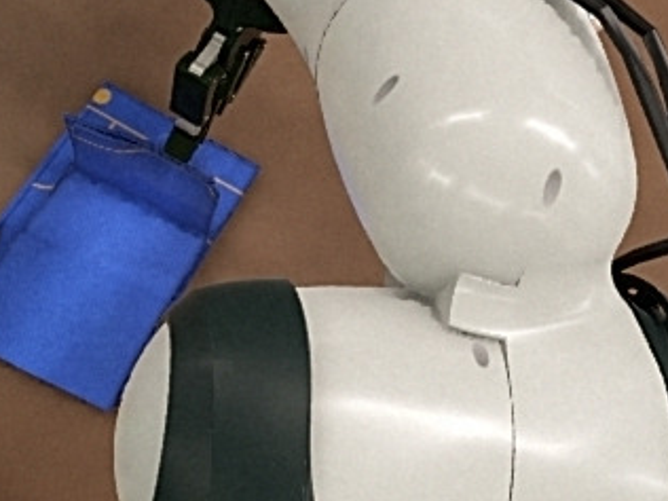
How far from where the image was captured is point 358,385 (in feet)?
0.963

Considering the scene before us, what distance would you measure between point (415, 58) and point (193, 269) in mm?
551

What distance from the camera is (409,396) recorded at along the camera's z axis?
0.968ft

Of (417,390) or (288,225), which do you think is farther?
(288,225)

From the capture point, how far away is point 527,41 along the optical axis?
0.309 m

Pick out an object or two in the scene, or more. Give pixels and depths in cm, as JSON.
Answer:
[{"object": "blue trousers", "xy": [132, 227], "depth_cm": 82.5}]

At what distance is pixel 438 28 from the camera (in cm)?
31.6

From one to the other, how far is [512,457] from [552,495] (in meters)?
0.018

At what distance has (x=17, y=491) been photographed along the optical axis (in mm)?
772

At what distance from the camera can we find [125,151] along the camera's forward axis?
0.783 m

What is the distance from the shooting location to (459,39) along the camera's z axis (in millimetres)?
311

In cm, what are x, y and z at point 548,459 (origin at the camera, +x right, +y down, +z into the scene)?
(6.6, 6.4, 30.3)

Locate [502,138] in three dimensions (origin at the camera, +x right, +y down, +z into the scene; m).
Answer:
(0.050, -0.033, 0.290)

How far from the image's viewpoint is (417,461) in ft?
0.950

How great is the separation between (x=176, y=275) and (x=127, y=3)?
0.284m

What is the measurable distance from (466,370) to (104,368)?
53.8cm

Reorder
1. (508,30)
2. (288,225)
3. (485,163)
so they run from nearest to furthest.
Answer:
(485,163) < (508,30) < (288,225)
